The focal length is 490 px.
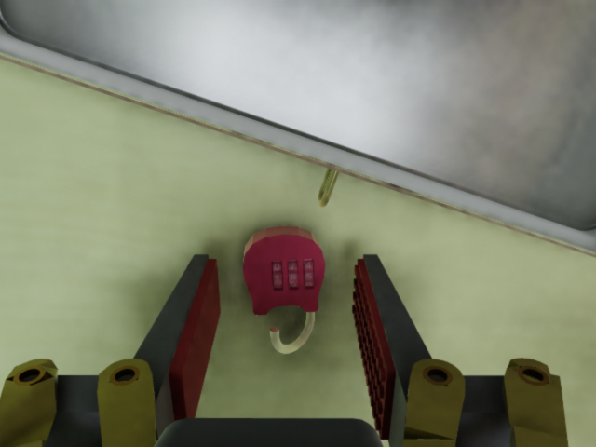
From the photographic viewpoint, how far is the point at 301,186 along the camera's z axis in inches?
7.34

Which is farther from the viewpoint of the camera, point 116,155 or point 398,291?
point 398,291

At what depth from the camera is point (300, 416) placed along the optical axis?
21.1cm

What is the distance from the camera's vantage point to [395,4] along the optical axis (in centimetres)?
17.0

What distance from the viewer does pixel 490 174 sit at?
0.187 m

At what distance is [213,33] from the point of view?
6.63 inches

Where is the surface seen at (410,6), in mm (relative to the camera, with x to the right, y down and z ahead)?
(39, -75, 171)

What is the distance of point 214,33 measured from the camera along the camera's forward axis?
0.168m

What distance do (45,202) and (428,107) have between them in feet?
0.481

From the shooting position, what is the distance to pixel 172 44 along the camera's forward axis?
6.63 inches

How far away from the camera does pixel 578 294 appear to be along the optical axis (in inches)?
8.07

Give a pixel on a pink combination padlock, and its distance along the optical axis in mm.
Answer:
(295, 267), 180 mm

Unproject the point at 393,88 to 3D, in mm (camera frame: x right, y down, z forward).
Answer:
(34, -49, 177)

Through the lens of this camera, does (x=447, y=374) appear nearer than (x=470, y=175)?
Yes

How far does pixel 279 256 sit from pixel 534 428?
0.105m

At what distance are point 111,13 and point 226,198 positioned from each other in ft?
0.244

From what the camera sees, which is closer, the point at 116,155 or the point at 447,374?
the point at 447,374

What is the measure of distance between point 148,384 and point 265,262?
0.085 meters
